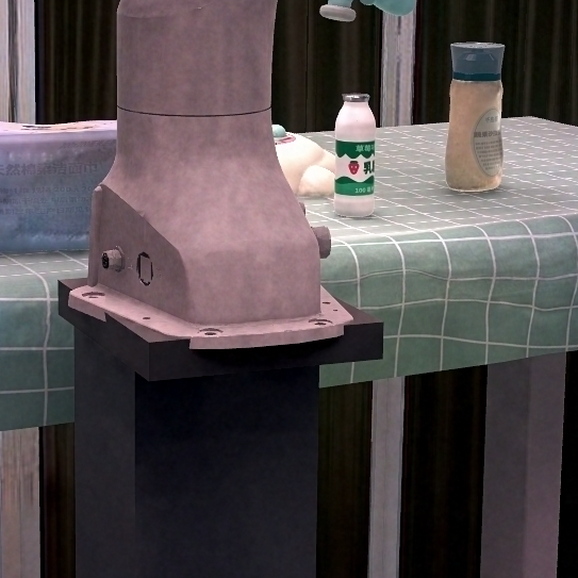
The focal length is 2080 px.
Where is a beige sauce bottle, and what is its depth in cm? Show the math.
Location: (465, 141)
Endpoints: (474, 81), (474, 191)
Span in the image = 191 - 81 = 110 px
Physical span ≈ 11.0 cm
Depth = focal length * physical span / span in the image = 2080 * 11.0 / 110 = 208.0 cm
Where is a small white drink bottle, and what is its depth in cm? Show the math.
Location: (347, 163)
Endpoints: (354, 217), (356, 93)
Span in the image = sqrt((356 - 354)^2 + (217 - 93)^2) = 124 px
Physical span ≈ 11.4 cm
Depth = focal length * physical span / span in the image = 2080 * 11.4 / 124 = 191.2 cm
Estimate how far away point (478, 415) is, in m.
2.810
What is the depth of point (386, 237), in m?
1.830
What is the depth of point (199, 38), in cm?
142.4
